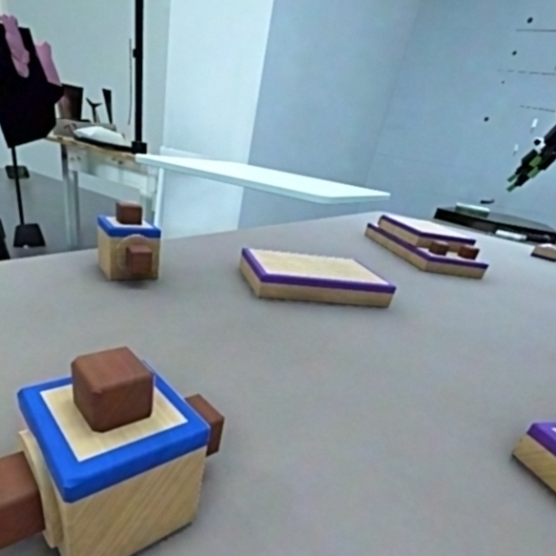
measured depth of the small toy block at (83, 434):
63 millimetres
distance the spot at (550, 334) to the small toy block at (83, 434):
325 millimetres
sensor-to-flat rectangular toy block at (345, 275) distance:
277 millimetres
the spot at (58, 467)-the spot at (396, 367) closer to camera:
The spot at (58, 467)
the spot at (307, 480) depth estimate:
106 millimetres
